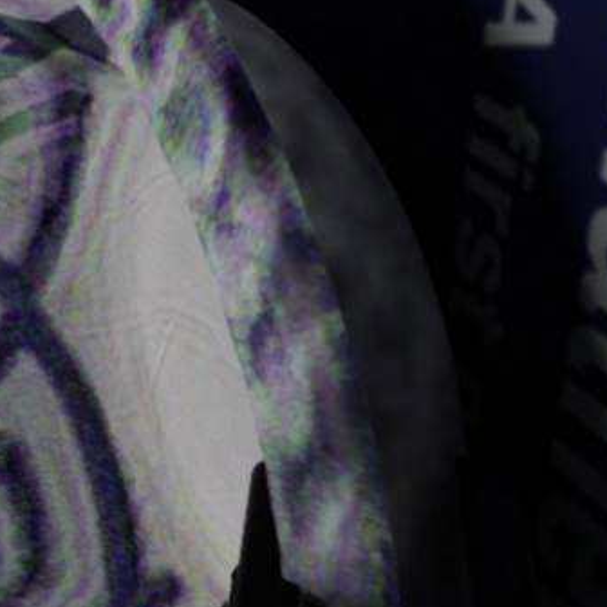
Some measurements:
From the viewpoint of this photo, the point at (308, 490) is 5 inches away.
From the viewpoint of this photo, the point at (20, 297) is 9 inches away.
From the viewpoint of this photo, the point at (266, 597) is 5 inches away.
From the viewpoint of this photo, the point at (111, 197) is 9 inches away.
